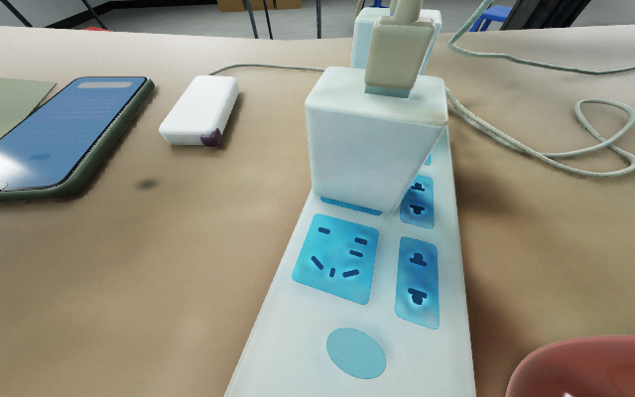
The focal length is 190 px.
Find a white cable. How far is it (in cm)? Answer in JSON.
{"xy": [501, 139], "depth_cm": 16.4}
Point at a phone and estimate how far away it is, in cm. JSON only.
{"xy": [45, 170], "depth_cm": 13.3}
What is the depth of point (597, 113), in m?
0.186
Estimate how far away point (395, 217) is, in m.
0.094
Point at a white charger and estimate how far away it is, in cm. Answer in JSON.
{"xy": [377, 125], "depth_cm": 5.8}
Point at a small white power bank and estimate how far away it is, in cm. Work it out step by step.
Position in the image: (188, 118)
Edges: (178, 101), (227, 120)
Size in pixels = sqrt((227 - 178)**2 + (120 - 101)**2) = 53 px
True size ~ 4.8 cm
Distance = focal length * true size / size in pixels = 190 * 4.8 / 53 = 17.2 cm
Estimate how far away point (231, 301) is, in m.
0.103
